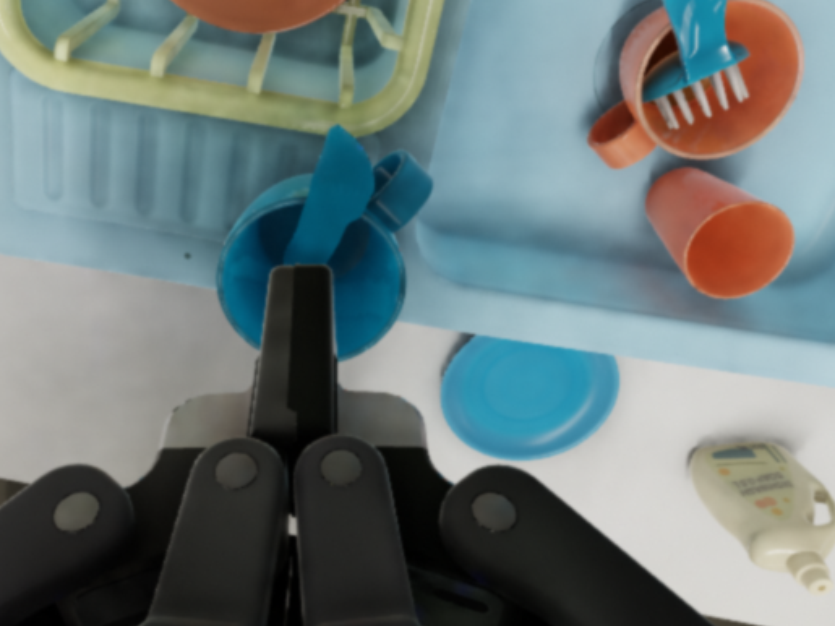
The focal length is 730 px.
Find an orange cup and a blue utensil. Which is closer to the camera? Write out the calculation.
Orange cup: pixel (723, 235), depth: about 31.0 cm
Blue utensil: pixel (334, 171), depth: about 18.6 cm
Comparison: 18.6 < 31.0
Closer: blue utensil
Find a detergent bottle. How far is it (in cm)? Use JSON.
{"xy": [774, 480], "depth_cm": 40.0}
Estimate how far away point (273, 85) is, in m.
0.253
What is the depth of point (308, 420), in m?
0.098
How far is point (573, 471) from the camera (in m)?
0.442
